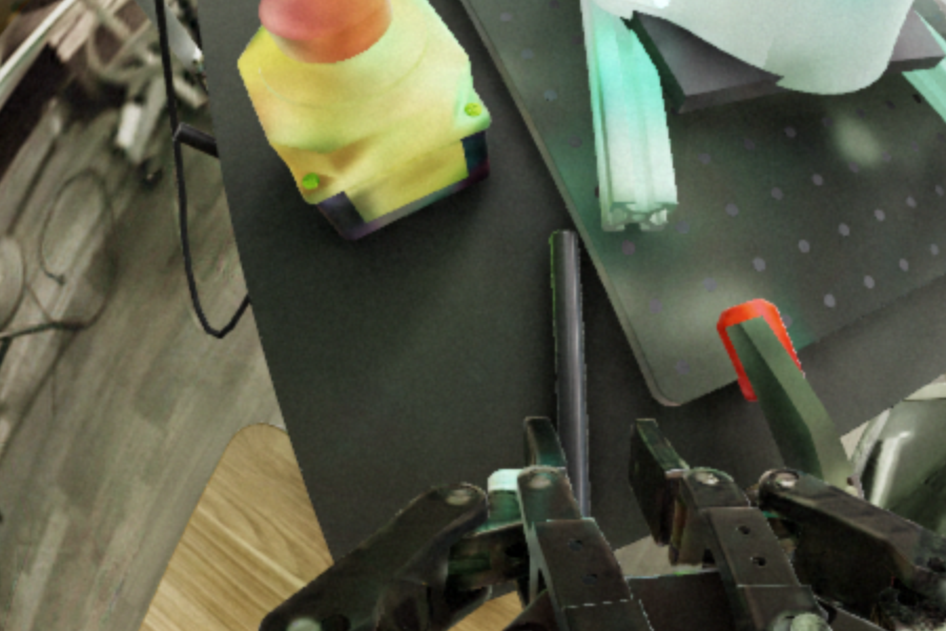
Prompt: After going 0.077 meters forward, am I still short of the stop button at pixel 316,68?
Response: no

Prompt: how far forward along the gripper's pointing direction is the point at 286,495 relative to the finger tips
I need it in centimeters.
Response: approx. 27.6 centimeters

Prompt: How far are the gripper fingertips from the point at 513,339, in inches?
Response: approx. 2.9 inches

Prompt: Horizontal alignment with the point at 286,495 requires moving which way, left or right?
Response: left

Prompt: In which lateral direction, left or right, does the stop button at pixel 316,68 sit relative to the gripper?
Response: left

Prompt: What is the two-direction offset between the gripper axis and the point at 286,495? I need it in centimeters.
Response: left by 22.0 centimeters, then down by 17.3 centimeters

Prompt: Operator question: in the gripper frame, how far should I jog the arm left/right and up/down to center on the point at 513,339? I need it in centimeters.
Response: left by 2.2 centimeters, then up by 1.9 centimeters

